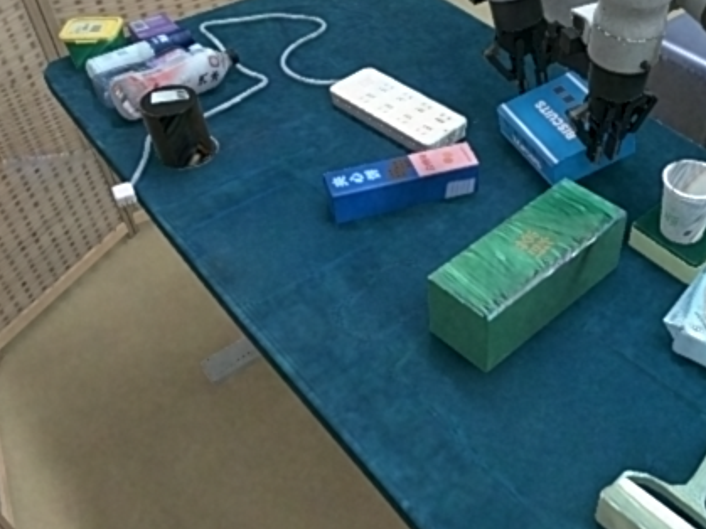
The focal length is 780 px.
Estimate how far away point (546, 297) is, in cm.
91.0
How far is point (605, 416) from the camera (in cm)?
85.6
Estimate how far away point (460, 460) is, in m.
0.82
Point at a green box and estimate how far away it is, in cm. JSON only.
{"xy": [494, 273], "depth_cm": 88.1}
